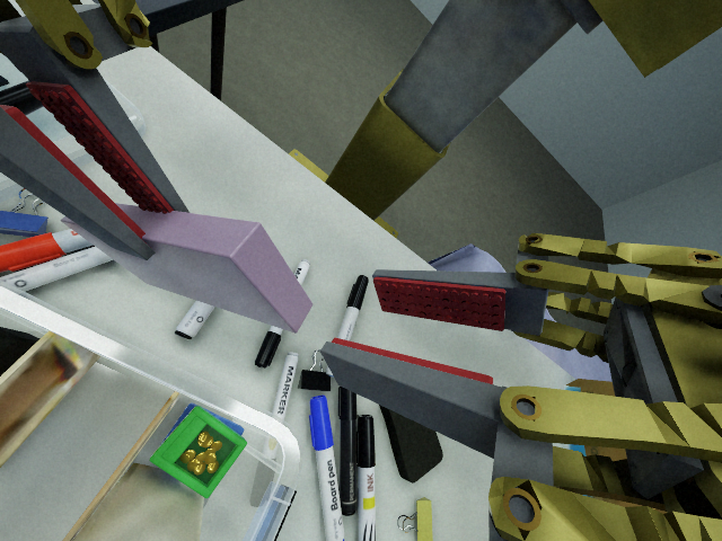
Are the camera and the black marker at (349, 466) separated by more than 20 inches?
no

Which would the camera see as farther away: the green square box at (195, 457) or the black binder clip at (316, 382)?
the black binder clip

From where the camera sits, does the point at (293, 82) lie nearer than the point at (666, 54)?
no

What's the depth of the point at (275, 405) in this frame, in inches? A rough figure will do.
11 inches

